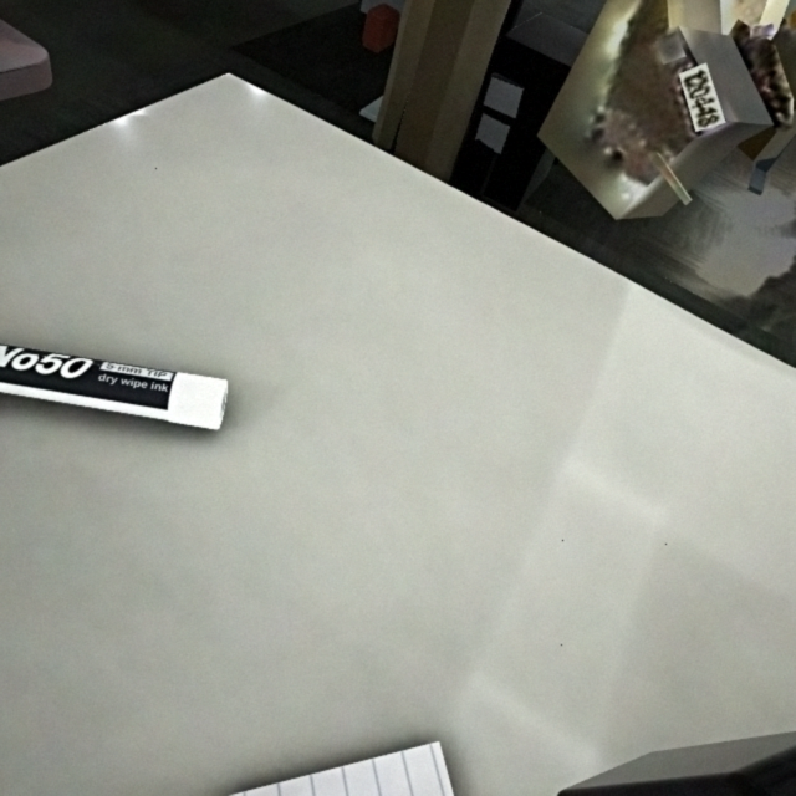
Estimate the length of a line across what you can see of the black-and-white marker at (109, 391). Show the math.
Physical span ≈ 1.7 cm
Edges: (106, 410), (114, 361)
Span in pixels = √((114 − 106)² + (410 − 361)²) = 50 px
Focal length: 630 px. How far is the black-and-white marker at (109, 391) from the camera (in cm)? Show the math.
Depth = focal length × physical span / span in pixels = 630 × 1.7 / 50 = 21.4 cm
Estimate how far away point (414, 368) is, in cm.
28.2
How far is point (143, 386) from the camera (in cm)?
21.8
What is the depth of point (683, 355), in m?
0.340
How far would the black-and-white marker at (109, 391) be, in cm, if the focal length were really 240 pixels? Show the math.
Depth = focal length × physical span / span in pixels = 240 × 1.7 / 50 = 8.2 cm
